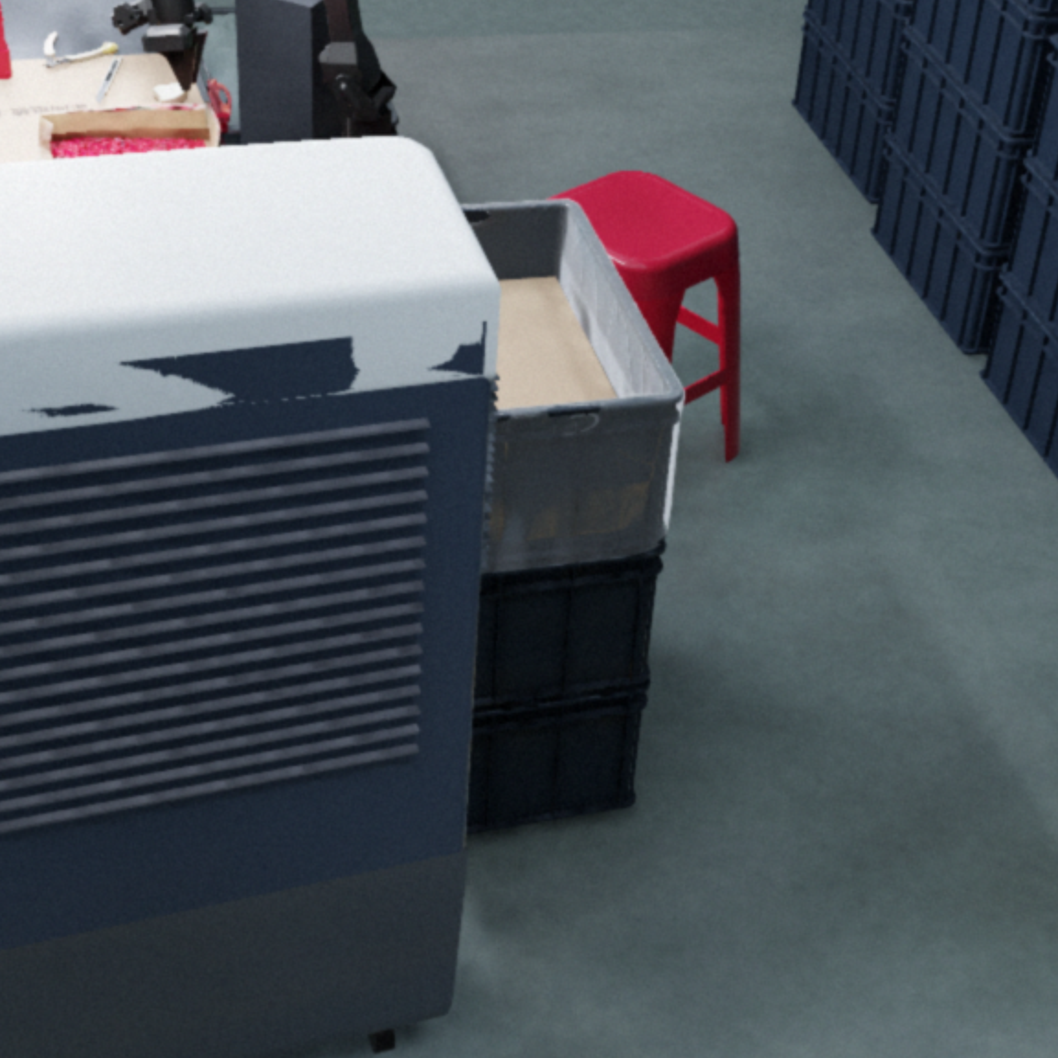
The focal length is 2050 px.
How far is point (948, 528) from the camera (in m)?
3.783
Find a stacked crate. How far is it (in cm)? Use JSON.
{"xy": [574, 730], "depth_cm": 296.0}
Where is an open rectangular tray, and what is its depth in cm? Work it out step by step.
Location: (105, 122)
Opposite edges: (37, 136), (218, 122)
Span in pixels = √((218 − 37)² + (136 − 122)²) = 182 px
True span ≈ 24.3 cm
Distance from the camera = focal length × true span / span in pixels = 2050 × 24.3 / 182 = 273.7 cm
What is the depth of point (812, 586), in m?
3.590
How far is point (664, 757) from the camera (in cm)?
319.7
